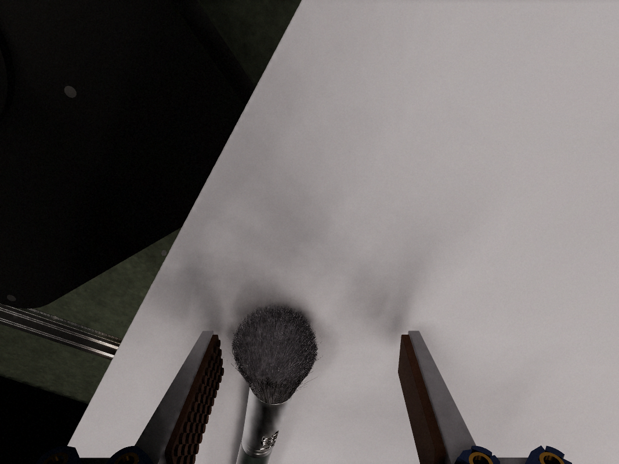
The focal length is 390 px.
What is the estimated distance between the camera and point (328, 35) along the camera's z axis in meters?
0.11

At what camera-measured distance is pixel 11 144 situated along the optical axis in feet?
1.50

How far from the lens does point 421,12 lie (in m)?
0.11

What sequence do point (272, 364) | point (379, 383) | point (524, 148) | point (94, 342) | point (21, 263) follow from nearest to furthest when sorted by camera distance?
point (524, 148) → point (272, 364) → point (379, 383) → point (21, 263) → point (94, 342)

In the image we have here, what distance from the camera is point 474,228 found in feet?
0.47

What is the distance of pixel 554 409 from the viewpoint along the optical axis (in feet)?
0.67

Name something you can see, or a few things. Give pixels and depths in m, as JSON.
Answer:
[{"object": "thick black makeup brush", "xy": [284, 353], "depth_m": 0.151}]

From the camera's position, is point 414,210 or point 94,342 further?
point 94,342

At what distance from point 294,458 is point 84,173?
1.335 ft

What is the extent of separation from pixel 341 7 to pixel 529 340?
160 millimetres

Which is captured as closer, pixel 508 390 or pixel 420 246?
pixel 420 246

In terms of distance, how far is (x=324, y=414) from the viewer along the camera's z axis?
21.0 centimetres

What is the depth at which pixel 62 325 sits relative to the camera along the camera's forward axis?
3.704 feet

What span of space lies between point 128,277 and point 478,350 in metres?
1.03

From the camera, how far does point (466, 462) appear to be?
100mm

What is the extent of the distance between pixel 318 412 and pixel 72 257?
1.544 ft

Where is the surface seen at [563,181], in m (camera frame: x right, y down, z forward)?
(0.088, -0.017, 0.133)

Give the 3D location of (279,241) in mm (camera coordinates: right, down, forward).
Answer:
(-11, 4, 150)
